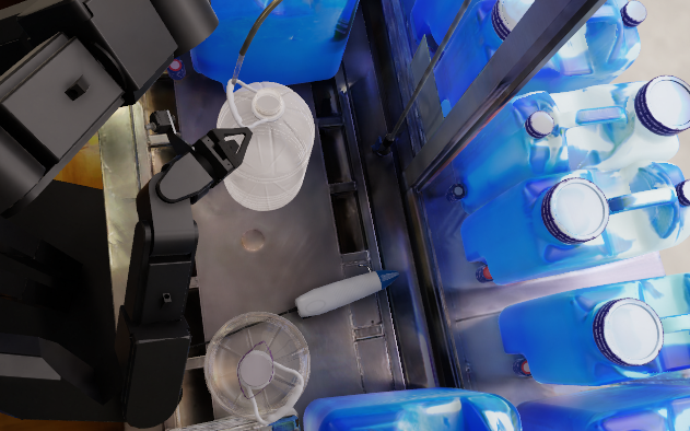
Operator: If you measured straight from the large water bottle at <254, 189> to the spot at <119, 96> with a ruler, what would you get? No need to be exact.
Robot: Roughly 66 centimetres
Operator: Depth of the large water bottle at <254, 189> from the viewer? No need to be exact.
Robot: Roughly 118 centimetres
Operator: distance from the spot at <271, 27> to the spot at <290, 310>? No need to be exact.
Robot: Roughly 60 centimetres
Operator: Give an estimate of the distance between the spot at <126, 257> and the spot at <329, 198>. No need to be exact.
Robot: Roughly 48 centimetres
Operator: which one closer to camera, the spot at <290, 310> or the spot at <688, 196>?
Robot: The spot at <688, 196>
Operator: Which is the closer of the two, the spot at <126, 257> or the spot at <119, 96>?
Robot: The spot at <119, 96>
